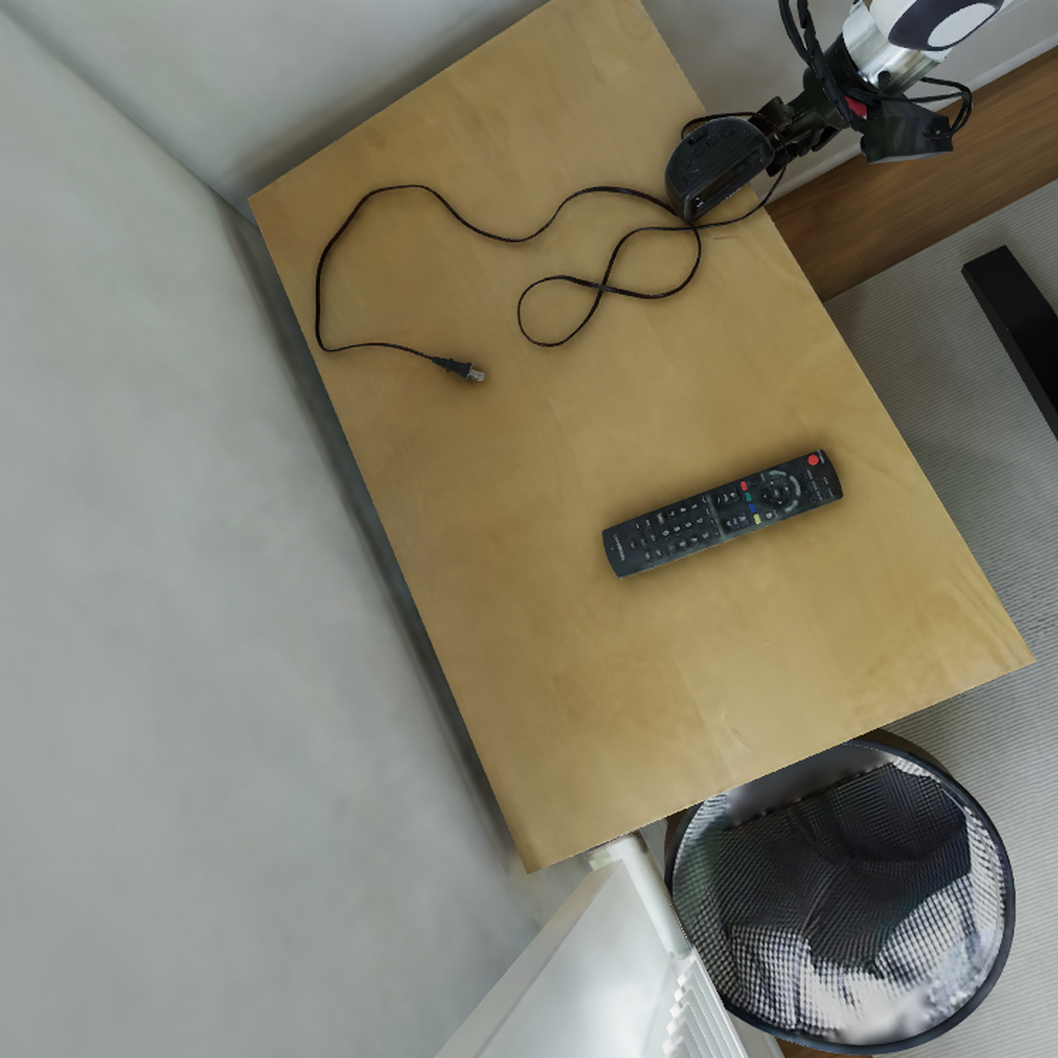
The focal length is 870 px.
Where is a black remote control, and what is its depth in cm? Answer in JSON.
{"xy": [783, 492], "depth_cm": 76.3}
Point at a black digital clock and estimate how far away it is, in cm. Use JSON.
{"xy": [732, 155], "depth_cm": 80.0}
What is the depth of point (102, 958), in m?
0.374
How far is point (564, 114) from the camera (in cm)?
90.3
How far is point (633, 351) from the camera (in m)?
0.847
